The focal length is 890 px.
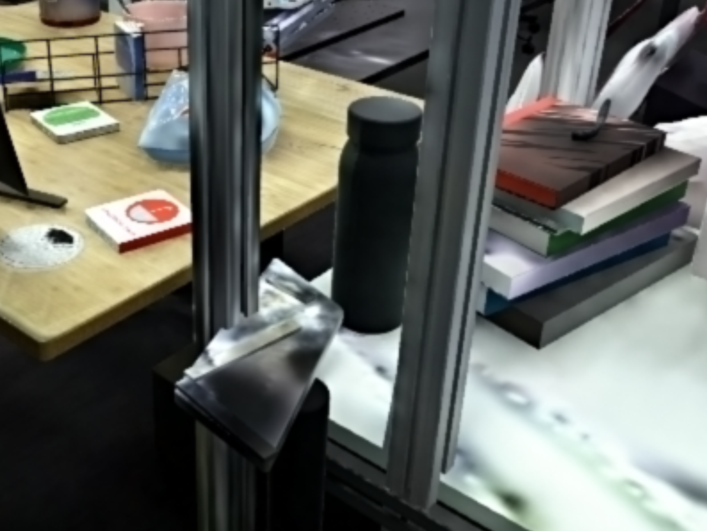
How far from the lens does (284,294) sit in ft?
2.795

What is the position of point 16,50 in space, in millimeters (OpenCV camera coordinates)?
(-567, -361, 1426)

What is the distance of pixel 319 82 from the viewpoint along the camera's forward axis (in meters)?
1.387

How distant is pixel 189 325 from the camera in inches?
82.56

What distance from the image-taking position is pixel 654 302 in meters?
0.994

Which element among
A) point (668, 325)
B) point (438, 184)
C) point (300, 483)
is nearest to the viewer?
point (438, 184)

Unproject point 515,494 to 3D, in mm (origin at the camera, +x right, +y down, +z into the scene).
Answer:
(123, 176, 734)

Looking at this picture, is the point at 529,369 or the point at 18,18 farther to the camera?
the point at 18,18

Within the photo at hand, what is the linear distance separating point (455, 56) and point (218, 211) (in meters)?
0.263

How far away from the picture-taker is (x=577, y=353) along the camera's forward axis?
0.902 metres

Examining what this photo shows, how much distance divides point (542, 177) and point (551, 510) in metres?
0.298

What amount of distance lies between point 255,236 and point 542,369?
30.3cm

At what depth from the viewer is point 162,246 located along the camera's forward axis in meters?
0.918

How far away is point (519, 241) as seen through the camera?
885mm

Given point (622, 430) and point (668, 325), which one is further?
point (668, 325)

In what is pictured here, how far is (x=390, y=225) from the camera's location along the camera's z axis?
83.4 centimetres

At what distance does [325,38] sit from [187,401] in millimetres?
1150
